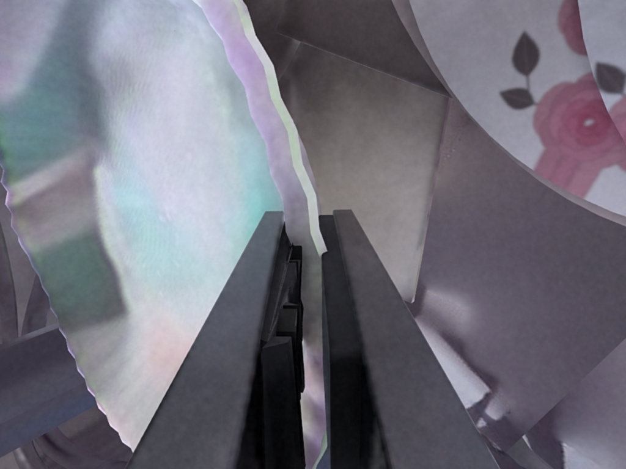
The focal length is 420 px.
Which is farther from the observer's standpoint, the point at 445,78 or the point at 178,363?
the point at 178,363

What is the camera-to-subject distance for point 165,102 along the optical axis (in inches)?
4.85

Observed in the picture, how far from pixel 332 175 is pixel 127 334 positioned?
0.13 metres

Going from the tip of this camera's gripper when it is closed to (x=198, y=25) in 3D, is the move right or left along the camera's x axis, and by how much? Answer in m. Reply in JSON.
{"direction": "left", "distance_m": 0.027}

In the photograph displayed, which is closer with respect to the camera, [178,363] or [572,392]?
[178,363]

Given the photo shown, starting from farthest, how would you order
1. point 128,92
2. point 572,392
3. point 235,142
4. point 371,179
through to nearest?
1. point 572,392
2. point 371,179
3. point 128,92
4. point 235,142

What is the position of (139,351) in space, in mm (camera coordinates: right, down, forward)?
(-69, 46, 167)

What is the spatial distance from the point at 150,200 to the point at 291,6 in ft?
0.41

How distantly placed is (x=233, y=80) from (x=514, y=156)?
0.269ft

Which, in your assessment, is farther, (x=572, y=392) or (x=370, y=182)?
(x=572, y=392)

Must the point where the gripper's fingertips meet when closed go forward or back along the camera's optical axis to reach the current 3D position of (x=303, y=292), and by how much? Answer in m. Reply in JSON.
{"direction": "back", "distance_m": 0.020}

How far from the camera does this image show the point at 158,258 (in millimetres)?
157

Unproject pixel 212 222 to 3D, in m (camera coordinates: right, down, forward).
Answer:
(-0.030, -0.004, 0.126)

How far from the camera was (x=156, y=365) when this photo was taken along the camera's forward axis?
16.2 centimetres

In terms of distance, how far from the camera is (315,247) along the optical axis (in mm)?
63

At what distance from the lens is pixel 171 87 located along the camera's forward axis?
120mm

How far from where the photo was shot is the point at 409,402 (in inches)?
1.26

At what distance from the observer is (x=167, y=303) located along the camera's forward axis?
6.48 inches

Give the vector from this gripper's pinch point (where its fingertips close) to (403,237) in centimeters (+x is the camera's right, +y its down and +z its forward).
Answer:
(4.8, -0.3, 13.4)

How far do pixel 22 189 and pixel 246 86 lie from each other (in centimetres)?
15.7

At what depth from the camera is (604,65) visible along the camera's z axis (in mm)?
104

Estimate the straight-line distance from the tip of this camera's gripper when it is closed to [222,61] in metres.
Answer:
0.06

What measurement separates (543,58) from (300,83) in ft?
0.48

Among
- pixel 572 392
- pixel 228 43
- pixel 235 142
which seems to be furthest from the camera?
pixel 572 392

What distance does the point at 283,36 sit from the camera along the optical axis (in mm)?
220

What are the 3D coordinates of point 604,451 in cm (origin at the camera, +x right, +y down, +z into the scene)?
(21.2, 15.8, 30.7)

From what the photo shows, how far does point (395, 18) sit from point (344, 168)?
0.260 ft
